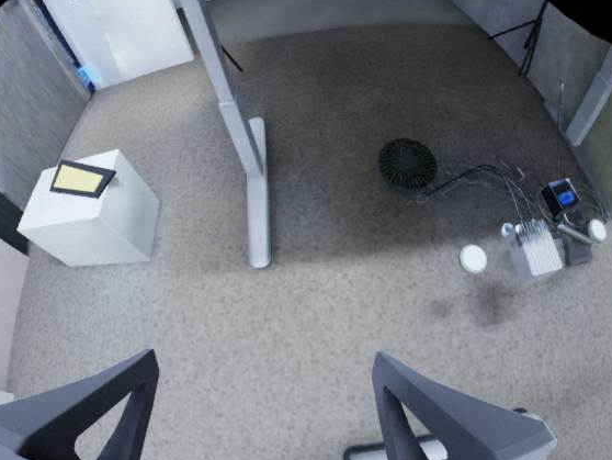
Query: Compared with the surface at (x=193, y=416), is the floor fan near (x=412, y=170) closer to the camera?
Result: No
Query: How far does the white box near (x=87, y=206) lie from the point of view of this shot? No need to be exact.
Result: 76 centimeters
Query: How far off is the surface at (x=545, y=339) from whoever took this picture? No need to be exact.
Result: 75 centimeters
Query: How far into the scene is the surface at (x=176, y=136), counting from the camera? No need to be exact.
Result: 131 centimeters
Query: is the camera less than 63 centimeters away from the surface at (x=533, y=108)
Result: No
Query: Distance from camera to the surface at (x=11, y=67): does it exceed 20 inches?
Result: Yes
